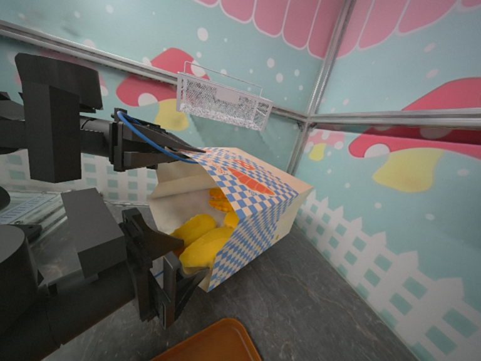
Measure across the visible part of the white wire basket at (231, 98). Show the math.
Actual size ≈ 24.3 cm
Edge pixels: (177, 84), (269, 115)
Apparent size = √((269 − 177)² + (115 − 84)²) = 97 px
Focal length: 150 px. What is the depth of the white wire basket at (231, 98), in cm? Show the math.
Distance from the camera = focal length × actual size / apparent size = 150 × 24.3 / 97 = 37.6 cm
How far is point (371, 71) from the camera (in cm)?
44.7
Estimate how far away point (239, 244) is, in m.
0.239
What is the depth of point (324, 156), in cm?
56.5
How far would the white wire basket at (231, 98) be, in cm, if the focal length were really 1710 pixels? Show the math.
Distance from the camera = focal length × actual size / apparent size = 1710 × 24.3 / 97 = 428.4 cm
